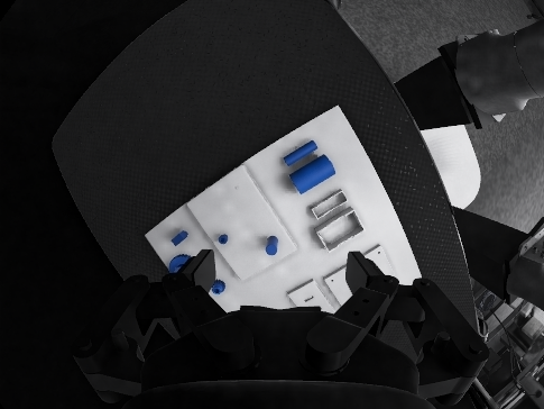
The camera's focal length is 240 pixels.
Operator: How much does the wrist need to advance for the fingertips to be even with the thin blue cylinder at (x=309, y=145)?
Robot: 19.2 centimetres
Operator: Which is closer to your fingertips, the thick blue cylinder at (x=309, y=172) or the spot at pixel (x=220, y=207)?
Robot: the thick blue cylinder at (x=309, y=172)
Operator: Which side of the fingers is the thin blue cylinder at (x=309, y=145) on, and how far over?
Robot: right by 3.9 centimetres
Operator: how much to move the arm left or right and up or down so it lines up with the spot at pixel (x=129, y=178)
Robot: left by 26.5 centimetres; up by 4.7 centimetres
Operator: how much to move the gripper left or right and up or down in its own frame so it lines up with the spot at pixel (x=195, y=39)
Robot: left by 14.2 centimetres; up by 27.6 centimetres
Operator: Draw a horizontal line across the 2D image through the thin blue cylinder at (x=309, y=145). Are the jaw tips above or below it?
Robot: below
